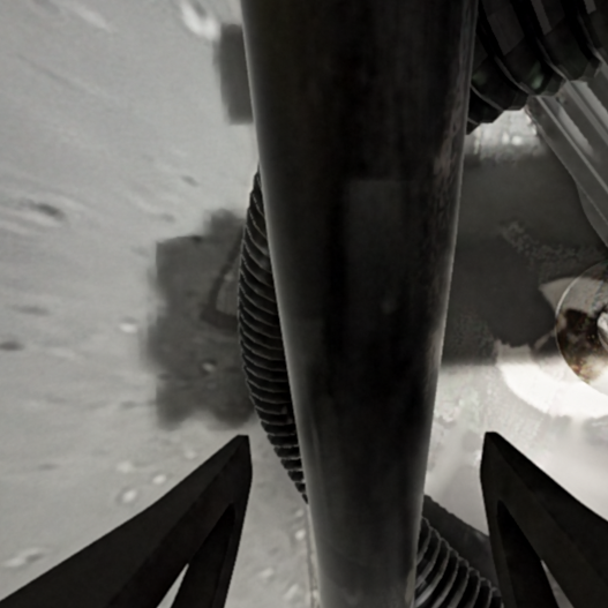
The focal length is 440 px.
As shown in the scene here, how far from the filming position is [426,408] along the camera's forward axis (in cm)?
9.2

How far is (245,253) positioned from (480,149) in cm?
11.5

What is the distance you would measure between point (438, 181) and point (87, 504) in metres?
0.189

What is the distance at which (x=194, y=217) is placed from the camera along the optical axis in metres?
0.189

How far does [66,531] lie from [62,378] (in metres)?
0.057

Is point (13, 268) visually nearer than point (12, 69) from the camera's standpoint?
No

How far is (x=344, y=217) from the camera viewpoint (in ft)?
0.201

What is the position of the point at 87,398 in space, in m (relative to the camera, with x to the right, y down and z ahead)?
(-0.081, 0.033, 0.189)

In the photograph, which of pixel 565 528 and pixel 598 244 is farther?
pixel 598 244

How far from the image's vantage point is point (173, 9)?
0.461ft

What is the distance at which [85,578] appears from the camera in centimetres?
6.6

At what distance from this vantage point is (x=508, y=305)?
8.47 inches

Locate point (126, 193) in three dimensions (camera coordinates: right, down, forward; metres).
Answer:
(-0.064, -0.044, 0.171)

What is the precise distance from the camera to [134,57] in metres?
0.145

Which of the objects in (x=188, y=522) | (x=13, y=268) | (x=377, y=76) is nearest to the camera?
(x=377, y=76)

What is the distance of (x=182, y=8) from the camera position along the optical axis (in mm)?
141

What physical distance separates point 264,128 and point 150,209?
0.425 feet
